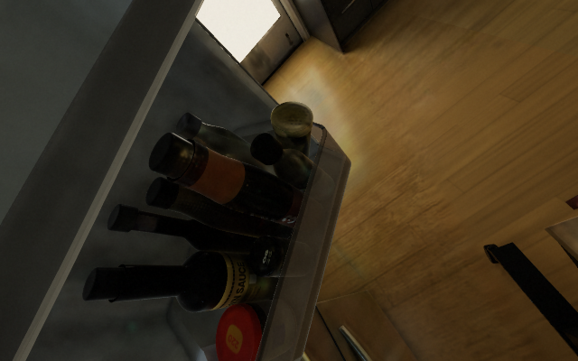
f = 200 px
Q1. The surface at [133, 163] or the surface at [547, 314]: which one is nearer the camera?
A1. The surface at [133, 163].

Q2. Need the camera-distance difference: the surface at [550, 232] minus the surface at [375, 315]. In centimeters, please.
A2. -52.7 cm.

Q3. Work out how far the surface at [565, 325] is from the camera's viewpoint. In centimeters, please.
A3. 60.9 cm.

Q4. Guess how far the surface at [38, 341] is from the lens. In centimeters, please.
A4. 20.7 cm.

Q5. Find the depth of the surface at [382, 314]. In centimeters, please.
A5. 92.6 cm.

